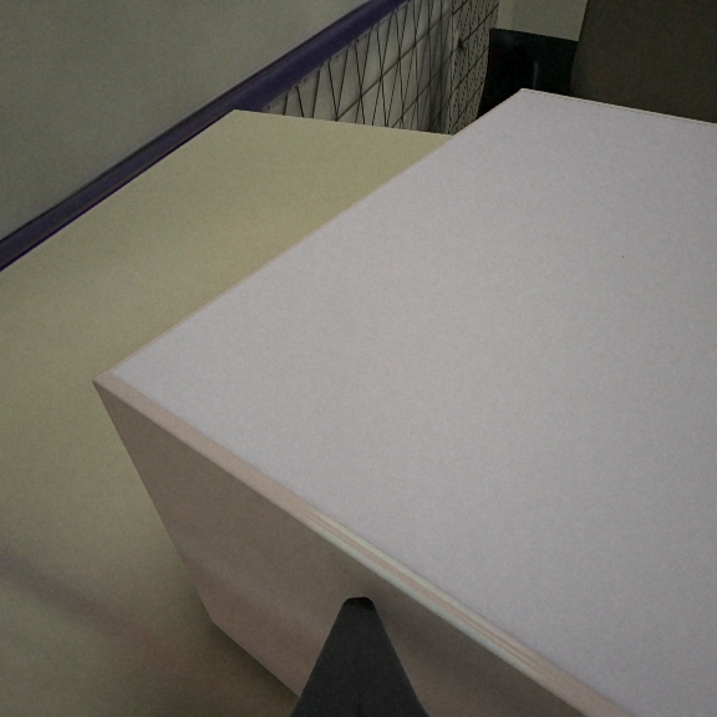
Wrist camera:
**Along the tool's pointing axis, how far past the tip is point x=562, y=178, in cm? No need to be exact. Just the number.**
12

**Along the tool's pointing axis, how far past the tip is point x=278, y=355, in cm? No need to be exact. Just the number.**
4

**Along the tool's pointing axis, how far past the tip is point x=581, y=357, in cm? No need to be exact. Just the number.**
4

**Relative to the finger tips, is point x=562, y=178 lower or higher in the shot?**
higher

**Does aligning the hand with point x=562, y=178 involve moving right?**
yep

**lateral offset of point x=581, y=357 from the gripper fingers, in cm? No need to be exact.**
5 to the right

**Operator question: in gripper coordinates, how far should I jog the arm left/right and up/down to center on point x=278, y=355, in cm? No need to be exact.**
2 to the left; 4 up

